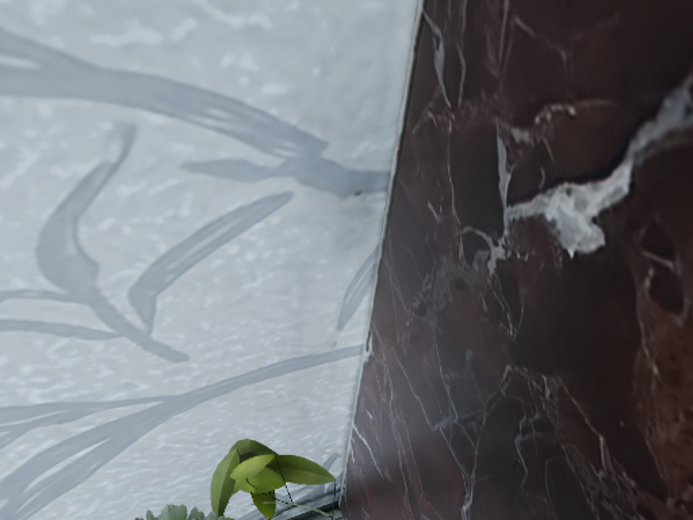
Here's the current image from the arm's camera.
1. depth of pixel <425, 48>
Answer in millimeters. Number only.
225
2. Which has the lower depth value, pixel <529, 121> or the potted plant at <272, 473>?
pixel <529, 121>
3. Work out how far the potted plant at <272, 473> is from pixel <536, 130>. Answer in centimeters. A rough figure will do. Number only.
20
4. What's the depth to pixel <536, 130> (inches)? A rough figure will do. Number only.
7
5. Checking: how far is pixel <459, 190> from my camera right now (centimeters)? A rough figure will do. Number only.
23
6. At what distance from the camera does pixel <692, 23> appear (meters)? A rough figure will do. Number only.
0.12
